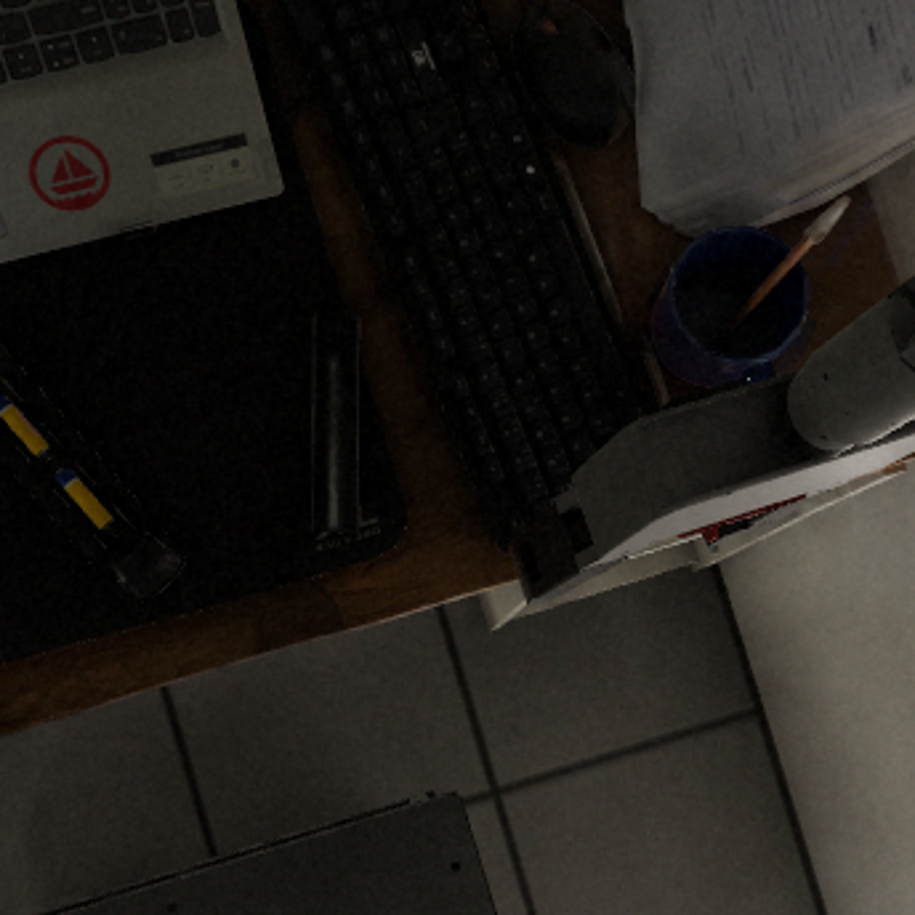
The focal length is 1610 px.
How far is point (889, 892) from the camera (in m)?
1.548
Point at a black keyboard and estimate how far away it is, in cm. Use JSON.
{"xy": [456, 283], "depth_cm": 103.0}
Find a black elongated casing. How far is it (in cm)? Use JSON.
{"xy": [333, 480], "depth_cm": 101.4}
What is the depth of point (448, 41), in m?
1.042
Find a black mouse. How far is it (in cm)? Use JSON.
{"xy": [586, 81], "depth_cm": 104.7}
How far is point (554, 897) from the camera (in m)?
1.779
